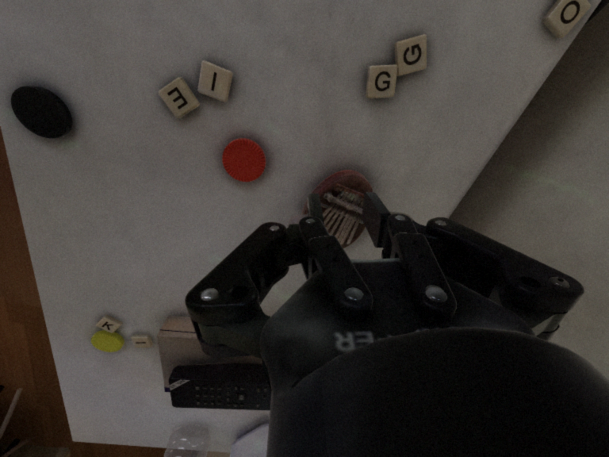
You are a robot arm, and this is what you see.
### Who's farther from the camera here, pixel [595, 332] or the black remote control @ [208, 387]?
That's the black remote control @ [208, 387].

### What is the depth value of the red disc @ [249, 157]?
Depth: 19.1 centimeters.

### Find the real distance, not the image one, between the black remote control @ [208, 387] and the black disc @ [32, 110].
Approximately 27.2 centimeters.

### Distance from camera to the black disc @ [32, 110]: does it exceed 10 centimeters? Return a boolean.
true

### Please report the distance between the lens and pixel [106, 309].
Maybe 27.1 centimeters.

